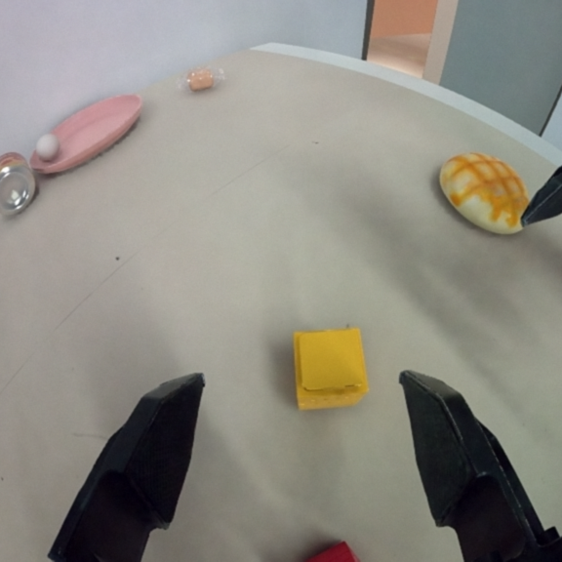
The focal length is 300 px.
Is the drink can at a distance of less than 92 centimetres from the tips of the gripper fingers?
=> Yes
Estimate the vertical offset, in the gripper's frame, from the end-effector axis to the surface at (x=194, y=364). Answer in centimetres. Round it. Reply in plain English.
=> The up/down move of the end effector in its own frame that lines it up with the surface at (x=194, y=364) is 4 centimetres down.
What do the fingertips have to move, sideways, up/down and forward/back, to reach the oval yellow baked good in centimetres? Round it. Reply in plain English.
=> About 15 centimetres to the right, 7 centimetres up and 16 centimetres forward.
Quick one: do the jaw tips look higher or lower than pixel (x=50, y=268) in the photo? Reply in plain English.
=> The jaw tips are lower in the photo.
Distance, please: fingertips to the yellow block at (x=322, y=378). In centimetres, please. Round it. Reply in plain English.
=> roughly 3 centimetres
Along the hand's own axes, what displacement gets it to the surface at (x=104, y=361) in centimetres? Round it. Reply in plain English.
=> I'd say 14 centimetres to the left, 5 centimetres down and 5 centimetres forward.
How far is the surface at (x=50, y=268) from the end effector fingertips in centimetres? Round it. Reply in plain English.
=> Roughly 26 centimetres.
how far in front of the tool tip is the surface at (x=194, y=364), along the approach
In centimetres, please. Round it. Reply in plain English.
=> It's 6 centimetres.
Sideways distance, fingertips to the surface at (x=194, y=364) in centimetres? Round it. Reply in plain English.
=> Probably 7 centimetres to the left.
